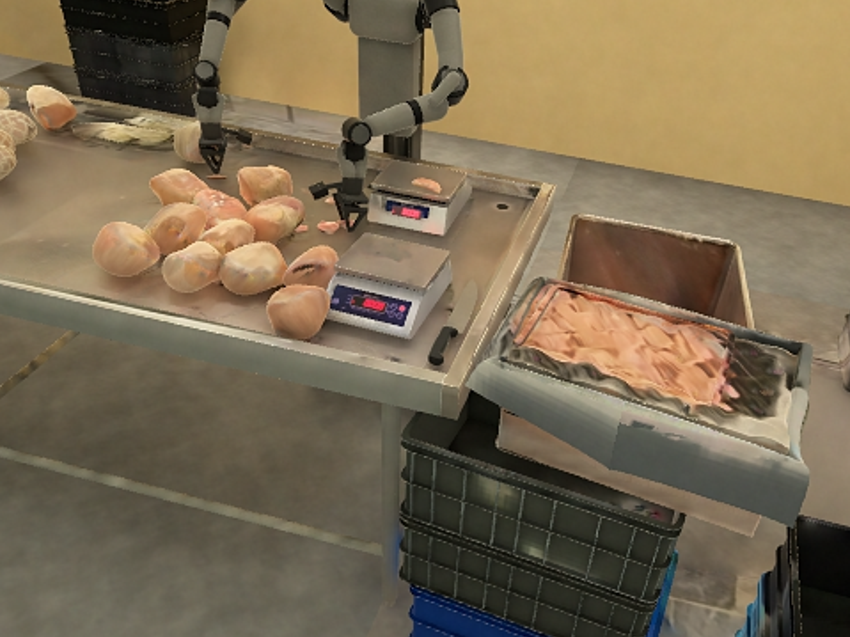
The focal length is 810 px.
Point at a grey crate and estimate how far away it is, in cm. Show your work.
Location: (572, 613)
Endpoints: (399, 549), (645, 634)
Apparent size = sqrt((645 - 399)**2 + (634 - 549)**2) = 260 px
True size ~ 58.7 cm
Distance = focal length * true size / apparent size = 810 * 58.7 / 260 = 182.9 cm
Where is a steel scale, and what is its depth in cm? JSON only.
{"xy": [385, 206], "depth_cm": 218.1}
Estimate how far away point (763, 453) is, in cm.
138.0
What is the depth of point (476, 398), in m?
2.054
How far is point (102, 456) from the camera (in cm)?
254.6
